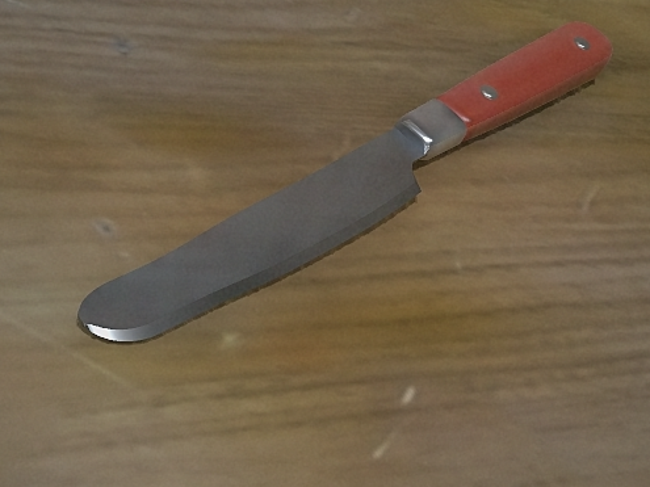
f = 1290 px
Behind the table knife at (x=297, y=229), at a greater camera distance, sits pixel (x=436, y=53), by 8.5cm.
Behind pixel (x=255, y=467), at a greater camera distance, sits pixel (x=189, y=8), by 10.7cm.
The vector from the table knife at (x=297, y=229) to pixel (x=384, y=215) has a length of 2.6cm.
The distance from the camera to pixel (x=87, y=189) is 28.5cm.
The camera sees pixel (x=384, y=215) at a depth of 30.8cm.
